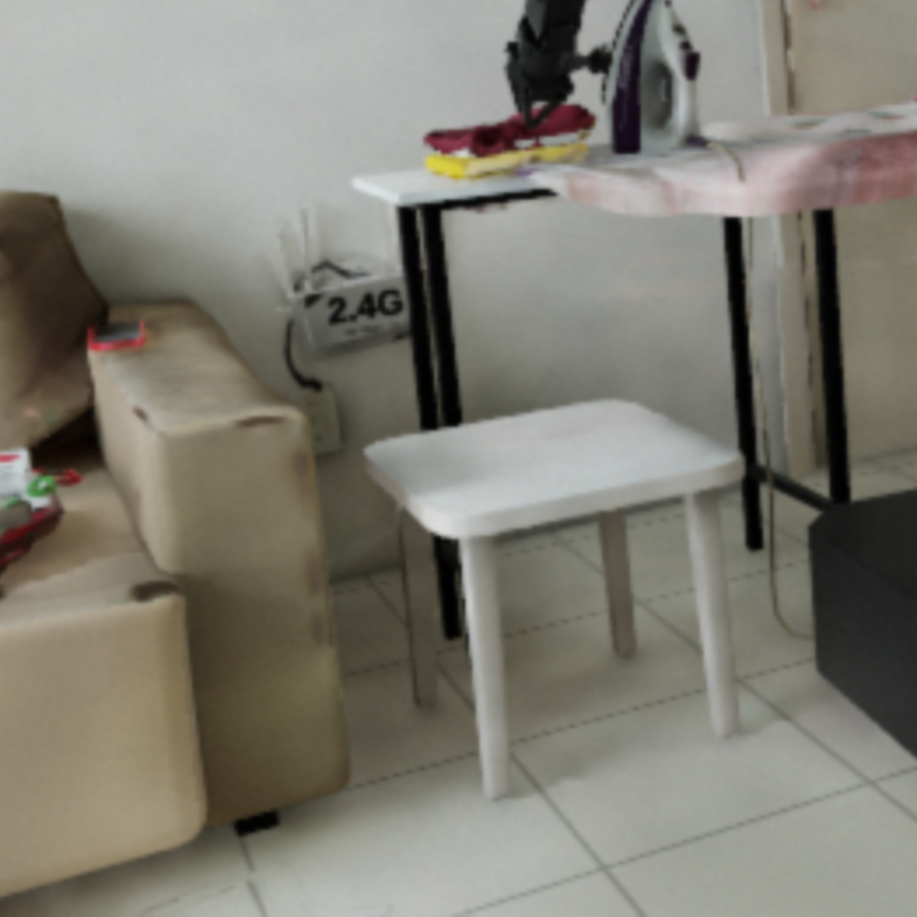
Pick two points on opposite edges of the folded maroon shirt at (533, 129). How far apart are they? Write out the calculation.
Actual size ~ 24.2 cm
Edge pixels: (427, 147), (594, 119)
Apparent size = sqrt((594 - 427)**2 + (147 - 119)**2) = 169 px
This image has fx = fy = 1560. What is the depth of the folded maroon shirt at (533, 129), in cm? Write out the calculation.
Distance from the camera = focal length * actual size / apparent size = 1560 * 24.2 / 169 = 223.4 cm
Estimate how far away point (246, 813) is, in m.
1.825
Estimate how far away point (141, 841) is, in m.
1.712
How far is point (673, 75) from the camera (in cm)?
220.5
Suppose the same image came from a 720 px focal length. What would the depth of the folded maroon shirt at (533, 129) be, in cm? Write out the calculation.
Distance from the camera = focal length * actual size / apparent size = 720 * 24.2 / 169 = 103.1 cm
